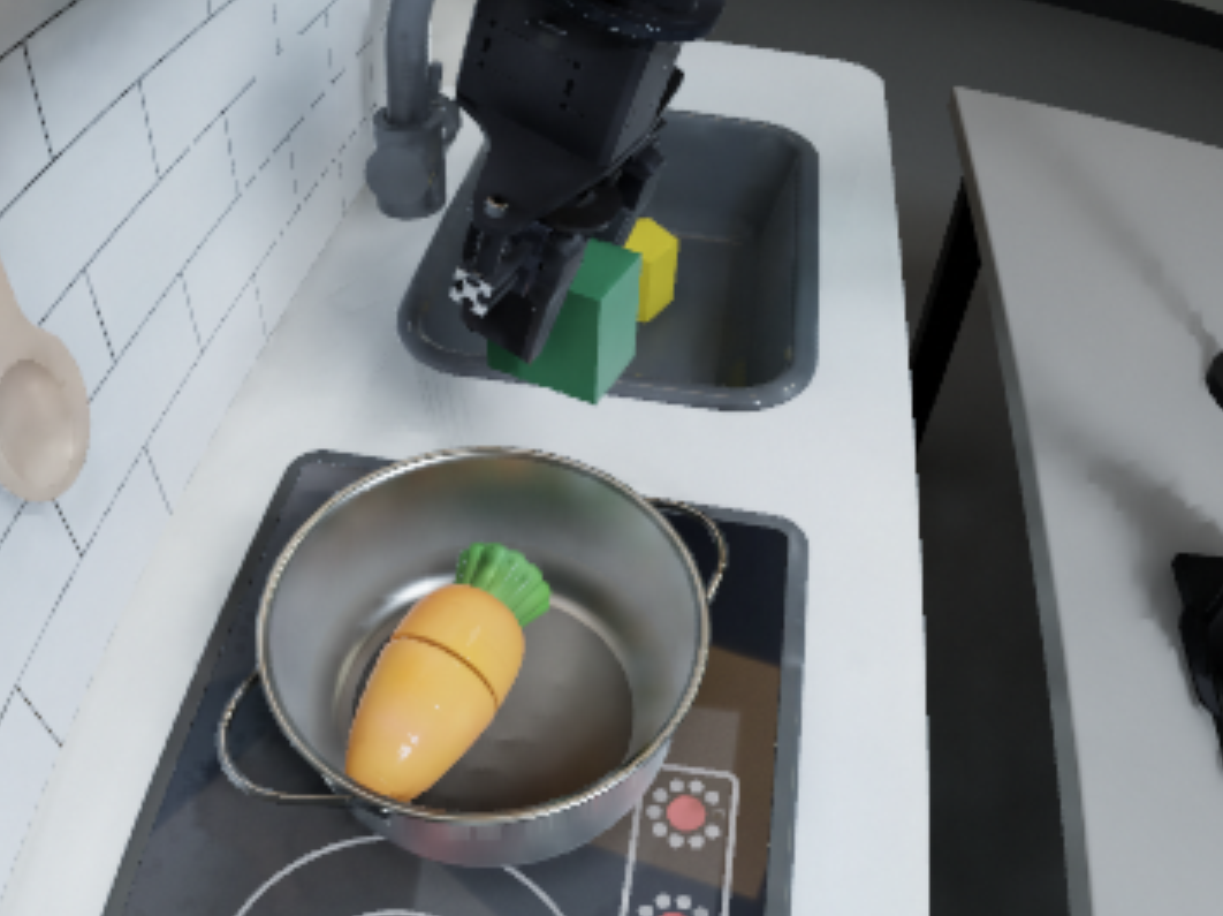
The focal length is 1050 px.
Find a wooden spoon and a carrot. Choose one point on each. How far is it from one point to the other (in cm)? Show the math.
Wooden spoon: pixel (32, 419), depth: about 22.7 cm
Carrot: pixel (454, 672), depth: about 27.3 cm
Difference in the image plane: about 12.1 cm
Depth difference = 27.3 - 22.7 = 4.6 cm
Total distance = sqrt(difference in the image plane^2 + depth difference^2) = sqrt(12.1^2 + 4.6^2) = 12.9 cm
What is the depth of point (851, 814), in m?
0.30
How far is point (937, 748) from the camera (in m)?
0.95
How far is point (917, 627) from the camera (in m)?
0.35
